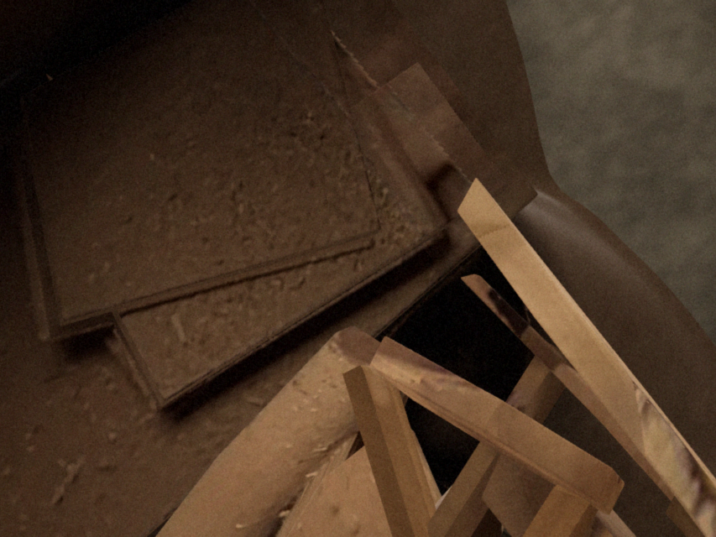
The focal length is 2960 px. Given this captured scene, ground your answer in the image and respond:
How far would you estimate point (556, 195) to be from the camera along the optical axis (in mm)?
2394

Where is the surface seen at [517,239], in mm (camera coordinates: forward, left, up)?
(1642, -89, 16)

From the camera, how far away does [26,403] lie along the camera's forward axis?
2018 mm

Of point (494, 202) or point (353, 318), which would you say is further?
point (353, 318)

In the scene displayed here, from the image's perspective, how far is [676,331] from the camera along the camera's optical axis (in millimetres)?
2343

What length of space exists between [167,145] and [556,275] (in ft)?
0.990

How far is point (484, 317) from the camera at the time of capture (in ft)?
6.852

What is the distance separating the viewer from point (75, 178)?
2.067m

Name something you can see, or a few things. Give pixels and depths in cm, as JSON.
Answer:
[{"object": "long wood plank", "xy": [539, 292], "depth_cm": 161.9}, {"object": "brown board", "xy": [175, 150], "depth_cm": 208.2}]

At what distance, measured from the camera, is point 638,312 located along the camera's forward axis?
2278 mm

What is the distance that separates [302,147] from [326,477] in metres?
0.382

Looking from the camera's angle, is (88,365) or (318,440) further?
(88,365)

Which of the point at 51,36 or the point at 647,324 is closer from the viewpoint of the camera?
the point at 51,36

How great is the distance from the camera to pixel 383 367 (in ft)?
5.451

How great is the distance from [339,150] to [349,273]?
9.0 centimetres

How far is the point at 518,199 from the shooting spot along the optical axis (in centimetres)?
211.6

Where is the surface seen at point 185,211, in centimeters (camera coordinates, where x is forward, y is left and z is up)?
(206.6, 12.1, 4.0)

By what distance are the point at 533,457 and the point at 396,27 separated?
24.70 inches
